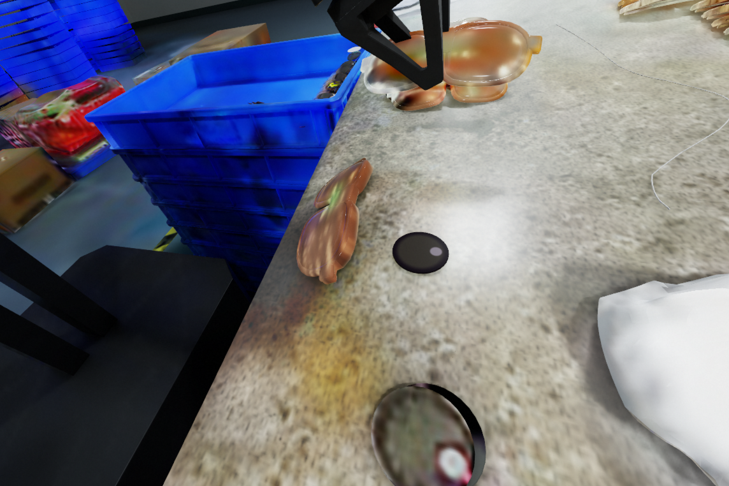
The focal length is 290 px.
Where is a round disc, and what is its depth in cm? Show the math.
Position in the image: (443, 451)
Edge pixels: (372, 447), (472, 437)
Size in pixels = sqrt((472 - 372)^2 + (447 - 437)^2) = 100 px
True size: about 3.9 cm
Depth = focal length * true size / size in pixels = 290 * 3.9 / 100 = 11.3 cm
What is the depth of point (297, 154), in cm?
54.6
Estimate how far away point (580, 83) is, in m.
0.30
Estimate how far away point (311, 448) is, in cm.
12.6
